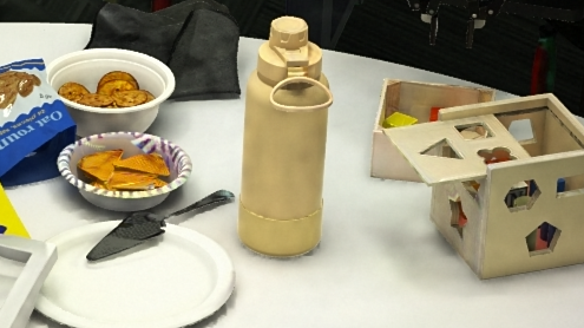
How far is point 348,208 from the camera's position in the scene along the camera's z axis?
3.990m

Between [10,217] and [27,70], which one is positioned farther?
[27,70]

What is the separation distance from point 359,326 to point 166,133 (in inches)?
18.01

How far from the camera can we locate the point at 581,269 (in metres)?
3.901

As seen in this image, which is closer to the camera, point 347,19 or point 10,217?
point 10,217

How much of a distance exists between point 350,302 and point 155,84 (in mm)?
462

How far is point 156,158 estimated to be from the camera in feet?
13.166

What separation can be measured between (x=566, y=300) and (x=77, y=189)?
0.574 meters

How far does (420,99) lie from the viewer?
4.140m

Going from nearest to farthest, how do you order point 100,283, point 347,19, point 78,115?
point 100,283 → point 78,115 → point 347,19

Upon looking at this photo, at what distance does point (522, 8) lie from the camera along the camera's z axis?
13.936 feet

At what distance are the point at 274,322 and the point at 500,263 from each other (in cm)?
27.1

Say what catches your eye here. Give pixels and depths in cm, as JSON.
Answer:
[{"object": "wooden shape sorter", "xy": [505, 235], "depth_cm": 384.9}, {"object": "metal spatula", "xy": [138, 223], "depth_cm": 390.4}, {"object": "snack bag", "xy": [1, 128], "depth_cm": 402.7}]

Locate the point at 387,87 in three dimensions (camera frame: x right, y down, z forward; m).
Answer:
(0.111, -0.089, 4.122)

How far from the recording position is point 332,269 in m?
3.872

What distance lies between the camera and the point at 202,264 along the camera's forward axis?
12.657 ft

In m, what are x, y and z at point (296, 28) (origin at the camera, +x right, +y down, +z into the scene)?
(0.005, -0.145, 3.799)

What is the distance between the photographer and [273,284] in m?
3.837
